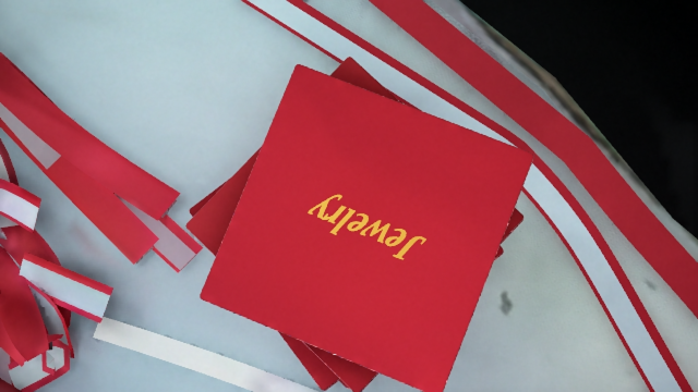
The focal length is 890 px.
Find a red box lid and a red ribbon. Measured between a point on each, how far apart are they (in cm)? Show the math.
Red box lid: pixel (402, 215), depth ≈ 30.6 cm
Red ribbon: pixel (460, 51), depth ≈ 39.8 cm
Offset in the image plane ≈ 7.8 cm
Depth offset = 39.8 - 30.6 = 9.2 cm
Straight-line distance = sqrt(offset in the image plane^2 + depth offset^2) = sqrt(7.8^2 + 9.2^2) = 12.1 cm
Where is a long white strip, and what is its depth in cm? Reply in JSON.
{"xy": [156, 342], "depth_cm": 39.2}
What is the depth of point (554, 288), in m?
0.387
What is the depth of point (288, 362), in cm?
39.0
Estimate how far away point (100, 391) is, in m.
0.393
